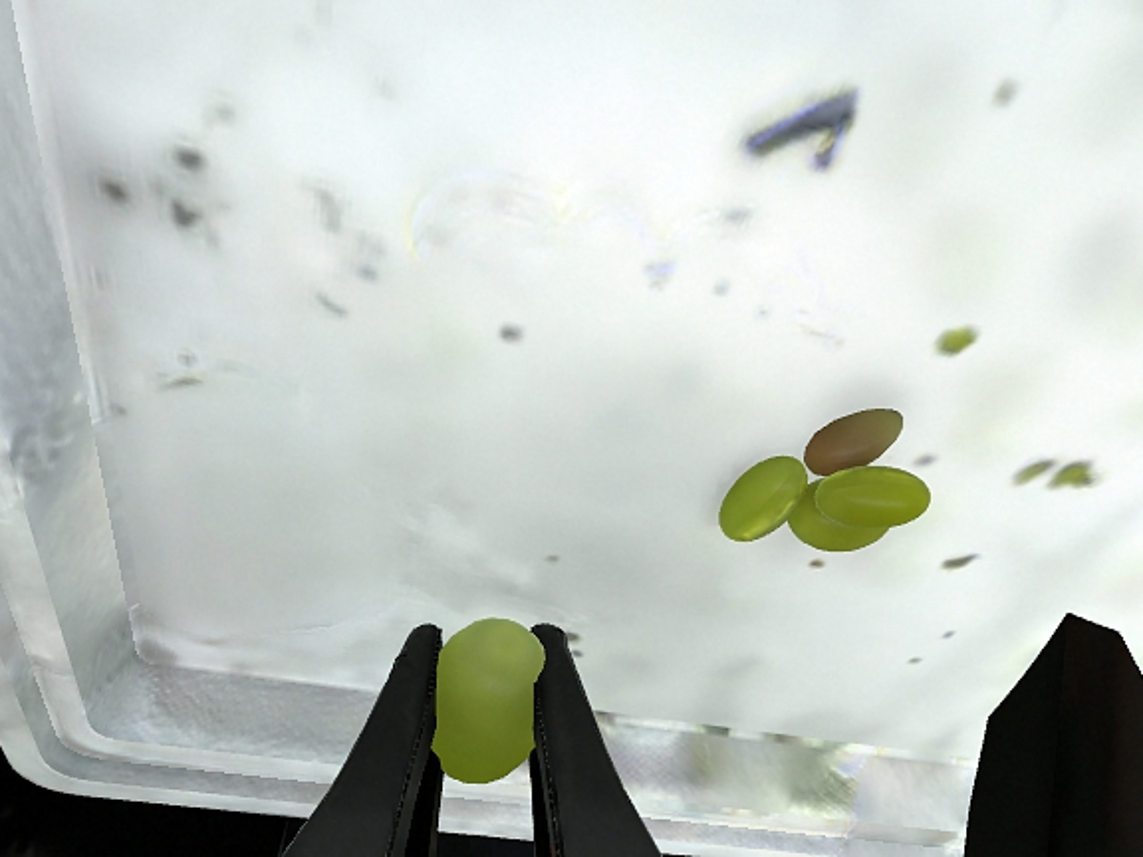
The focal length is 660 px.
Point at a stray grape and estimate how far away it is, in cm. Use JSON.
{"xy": [880, 427], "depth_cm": 16.4}
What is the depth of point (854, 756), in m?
0.268
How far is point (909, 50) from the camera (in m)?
0.118
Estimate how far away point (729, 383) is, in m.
0.162
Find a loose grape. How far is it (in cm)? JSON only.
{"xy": [901, 498], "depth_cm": 15.1}
